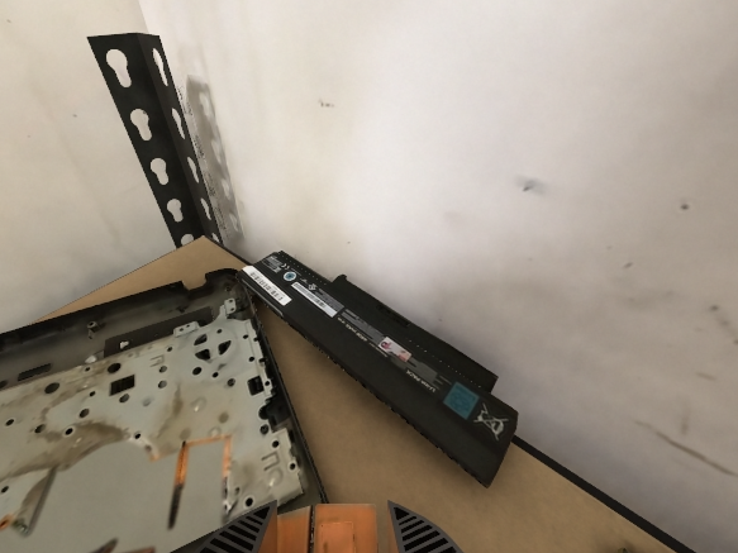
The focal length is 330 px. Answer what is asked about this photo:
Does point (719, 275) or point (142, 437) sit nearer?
point (719, 275)

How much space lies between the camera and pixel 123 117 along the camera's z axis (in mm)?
225

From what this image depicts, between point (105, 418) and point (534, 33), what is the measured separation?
269 millimetres

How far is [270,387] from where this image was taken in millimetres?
196

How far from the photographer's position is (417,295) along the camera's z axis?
0.22m

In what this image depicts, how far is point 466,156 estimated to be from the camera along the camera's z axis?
153 mm

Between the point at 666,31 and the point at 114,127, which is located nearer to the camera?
the point at 666,31

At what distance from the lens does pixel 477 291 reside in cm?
19.0

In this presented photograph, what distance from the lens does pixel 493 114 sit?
0.449 feet

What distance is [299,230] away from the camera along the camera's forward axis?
0.894 feet

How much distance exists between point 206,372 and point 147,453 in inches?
1.88

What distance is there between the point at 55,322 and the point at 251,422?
0.547 ft

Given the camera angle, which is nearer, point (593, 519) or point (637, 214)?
point (637, 214)

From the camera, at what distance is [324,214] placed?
0.788 feet

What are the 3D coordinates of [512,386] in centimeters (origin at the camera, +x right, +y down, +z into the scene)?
(8.6, 6.6, 21.3)

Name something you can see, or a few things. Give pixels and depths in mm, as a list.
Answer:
- black laptop battery (323, 310): 228 mm

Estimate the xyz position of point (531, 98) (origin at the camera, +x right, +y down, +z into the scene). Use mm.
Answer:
(61, -68, 126)

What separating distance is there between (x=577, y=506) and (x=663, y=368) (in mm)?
79
